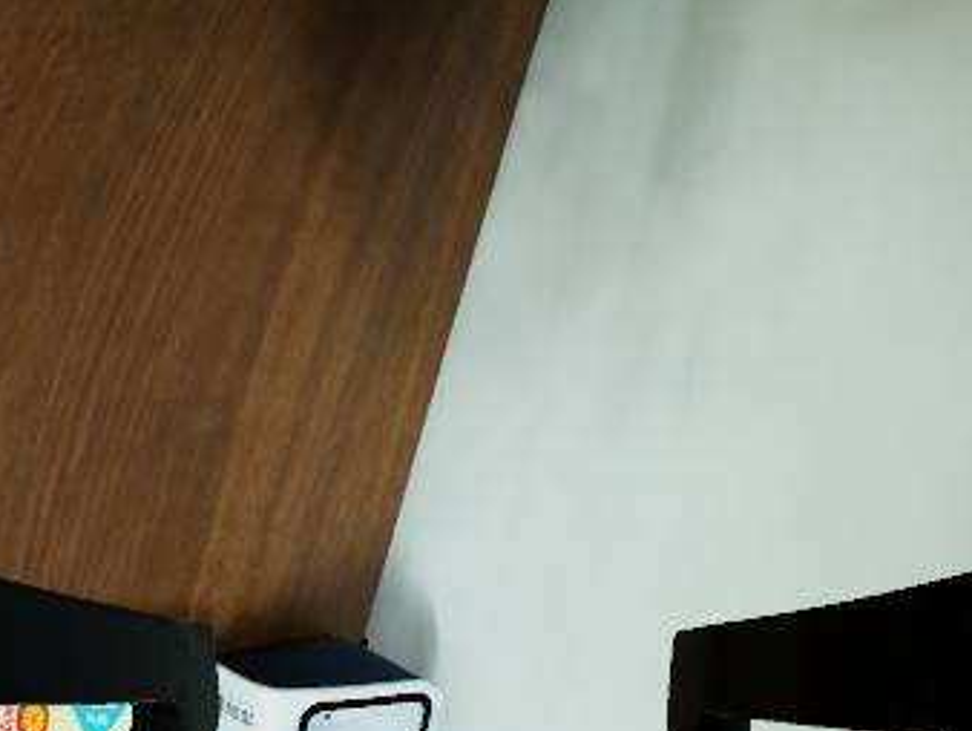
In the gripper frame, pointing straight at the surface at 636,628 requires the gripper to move down.
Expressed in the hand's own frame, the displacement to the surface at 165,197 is 13.5 centimeters to the left, 11.9 centimeters up and 20.2 centimeters forward.
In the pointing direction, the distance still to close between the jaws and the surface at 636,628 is 27.4 centimeters.
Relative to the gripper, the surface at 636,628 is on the right.
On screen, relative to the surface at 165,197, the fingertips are lower.
